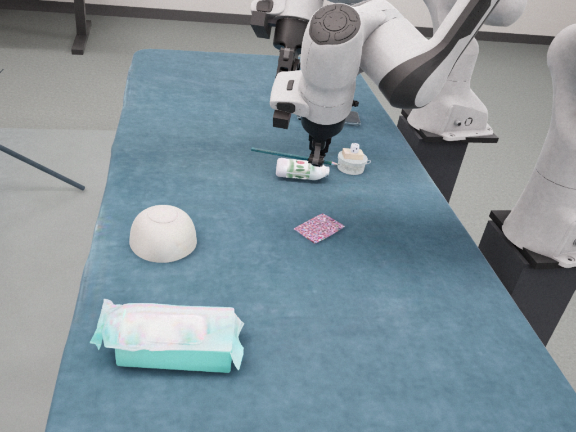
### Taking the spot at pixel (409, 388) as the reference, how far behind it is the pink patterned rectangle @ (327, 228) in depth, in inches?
11.4

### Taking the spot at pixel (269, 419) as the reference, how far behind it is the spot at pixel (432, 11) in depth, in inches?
26.0

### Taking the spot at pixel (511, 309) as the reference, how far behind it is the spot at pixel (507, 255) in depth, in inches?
6.6

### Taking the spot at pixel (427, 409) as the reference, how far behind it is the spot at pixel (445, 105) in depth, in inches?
26.4

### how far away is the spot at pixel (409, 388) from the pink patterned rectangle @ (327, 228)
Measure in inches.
14.5

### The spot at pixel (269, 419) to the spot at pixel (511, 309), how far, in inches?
18.1

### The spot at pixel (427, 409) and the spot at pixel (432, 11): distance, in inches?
38.4

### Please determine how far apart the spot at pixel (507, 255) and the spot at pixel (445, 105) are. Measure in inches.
18.6

